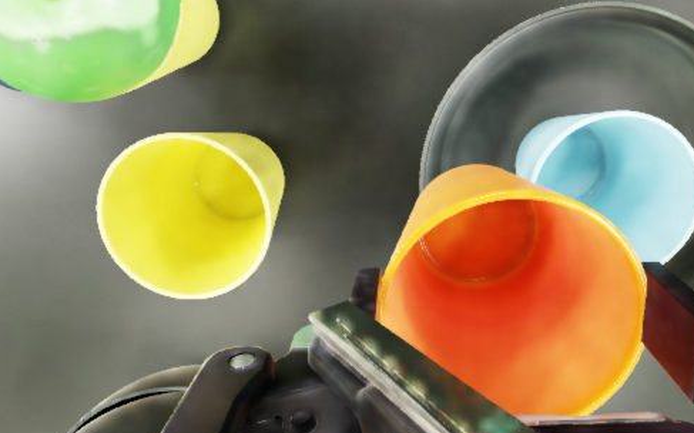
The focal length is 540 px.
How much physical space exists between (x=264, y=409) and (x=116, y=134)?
0.27 m

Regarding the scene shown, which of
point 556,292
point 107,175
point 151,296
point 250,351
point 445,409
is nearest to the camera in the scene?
point 445,409

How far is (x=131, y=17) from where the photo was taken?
202 millimetres

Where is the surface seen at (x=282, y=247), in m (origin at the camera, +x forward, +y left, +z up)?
(0.343, 0.038, -0.018)

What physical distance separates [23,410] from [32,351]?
4.6 centimetres

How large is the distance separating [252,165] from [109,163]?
133 mm

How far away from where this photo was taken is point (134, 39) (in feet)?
0.68

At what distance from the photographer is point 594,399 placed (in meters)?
0.16

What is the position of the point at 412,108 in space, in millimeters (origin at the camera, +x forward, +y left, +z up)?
(310, -39, 63)

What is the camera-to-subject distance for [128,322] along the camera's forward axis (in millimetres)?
368

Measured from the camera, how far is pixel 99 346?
0.38 meters

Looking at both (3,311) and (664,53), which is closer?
(664,53)

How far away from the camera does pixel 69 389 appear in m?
0.39

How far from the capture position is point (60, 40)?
194mm

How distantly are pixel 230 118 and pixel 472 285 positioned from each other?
17.6 cm

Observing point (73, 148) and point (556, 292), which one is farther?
point (73, 148)

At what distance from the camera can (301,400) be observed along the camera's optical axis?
11.1cm

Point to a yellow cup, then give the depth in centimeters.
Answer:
(153, 212), 29.2 centimeters
